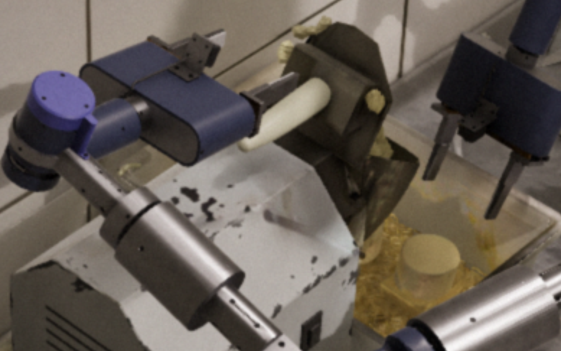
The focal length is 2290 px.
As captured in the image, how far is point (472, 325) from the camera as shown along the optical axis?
206.9 cm

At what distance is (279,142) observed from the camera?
2499 millimetres

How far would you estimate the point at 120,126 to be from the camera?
2.150m

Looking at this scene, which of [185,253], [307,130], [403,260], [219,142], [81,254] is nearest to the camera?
[185,253]

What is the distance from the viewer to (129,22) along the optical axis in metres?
2.632

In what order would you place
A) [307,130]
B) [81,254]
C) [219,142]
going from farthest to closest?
[307,130] > [81,254] > [219,142]

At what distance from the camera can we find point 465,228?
110.00 inches

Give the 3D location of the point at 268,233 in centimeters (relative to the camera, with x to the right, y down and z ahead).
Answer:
(-1.2, 6.0, 239.3)

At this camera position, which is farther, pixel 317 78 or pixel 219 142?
pixel 317 78

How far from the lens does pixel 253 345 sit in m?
1.984

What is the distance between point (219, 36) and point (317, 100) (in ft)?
0.519

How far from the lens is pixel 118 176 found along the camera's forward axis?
8.906ft

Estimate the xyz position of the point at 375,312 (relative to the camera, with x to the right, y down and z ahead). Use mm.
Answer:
(113, 163, 2725)

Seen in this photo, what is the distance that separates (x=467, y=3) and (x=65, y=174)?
1.245m

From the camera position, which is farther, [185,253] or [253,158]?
[253,158]

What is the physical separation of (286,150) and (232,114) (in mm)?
277

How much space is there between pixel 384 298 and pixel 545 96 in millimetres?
332

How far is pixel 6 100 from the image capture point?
253.1cm

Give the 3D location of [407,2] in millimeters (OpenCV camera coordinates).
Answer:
(170, -231, 3070)

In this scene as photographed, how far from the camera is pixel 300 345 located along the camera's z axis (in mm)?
2456

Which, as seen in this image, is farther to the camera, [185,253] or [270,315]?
[270,315]

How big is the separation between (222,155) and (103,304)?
248 mm

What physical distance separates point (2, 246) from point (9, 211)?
0.156 ft
